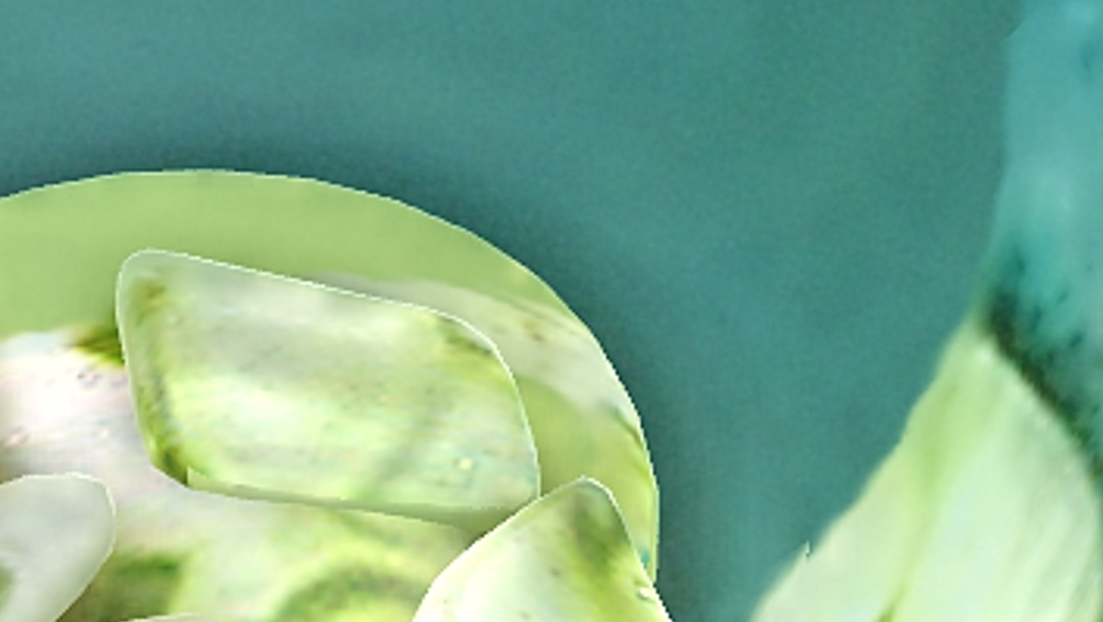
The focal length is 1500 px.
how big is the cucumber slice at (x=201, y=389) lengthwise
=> 5.6 centimetres
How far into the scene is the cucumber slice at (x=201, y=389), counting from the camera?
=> 19.6 centimetres
